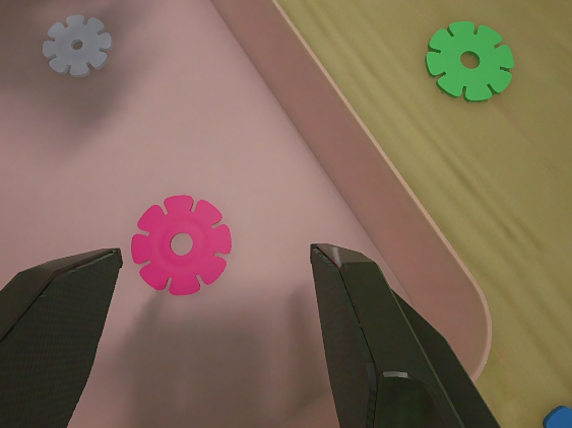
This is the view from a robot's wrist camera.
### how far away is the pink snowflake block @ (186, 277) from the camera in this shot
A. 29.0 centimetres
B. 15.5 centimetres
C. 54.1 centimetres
B

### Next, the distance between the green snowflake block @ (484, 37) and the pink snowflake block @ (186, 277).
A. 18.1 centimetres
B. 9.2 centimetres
A

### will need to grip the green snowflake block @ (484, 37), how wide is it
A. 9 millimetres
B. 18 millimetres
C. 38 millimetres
C

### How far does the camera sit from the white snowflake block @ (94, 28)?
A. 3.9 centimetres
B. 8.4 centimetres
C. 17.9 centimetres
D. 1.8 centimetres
C

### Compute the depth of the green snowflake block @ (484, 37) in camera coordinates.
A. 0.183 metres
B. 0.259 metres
A

